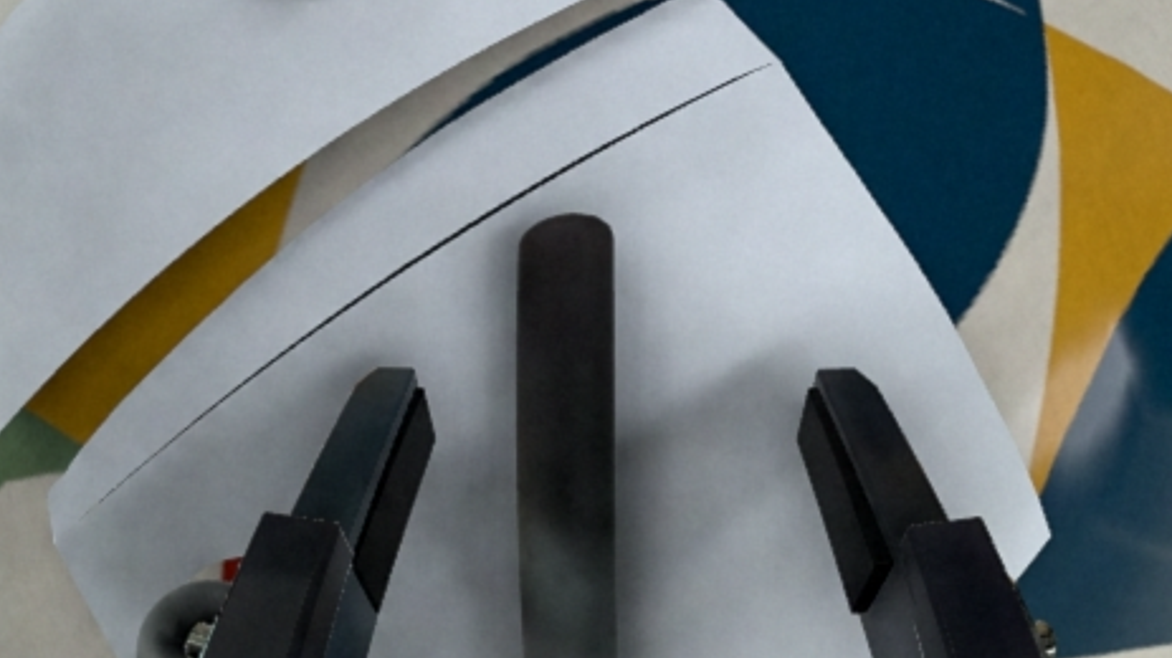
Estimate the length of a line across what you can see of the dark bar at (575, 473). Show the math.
Real size ≈ 1.5 cm
Endpoints: (516, 475), (617, 473)
Size in the image = √((617 - 516)² + (475 - 473)²) = 101 px
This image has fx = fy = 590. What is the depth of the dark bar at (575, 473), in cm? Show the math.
Distance from the camera = focal length × real size / size in the image = 590 × 1.5 / 101 = 8.8 cm
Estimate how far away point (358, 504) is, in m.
0.066
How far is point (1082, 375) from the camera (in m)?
0.108
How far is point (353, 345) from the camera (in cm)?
10.2
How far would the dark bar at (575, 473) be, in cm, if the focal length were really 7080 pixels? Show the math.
Distance from the camera = focal length × real size / size in the image = 7080 × 1.5 / 101 = 105.1 cm
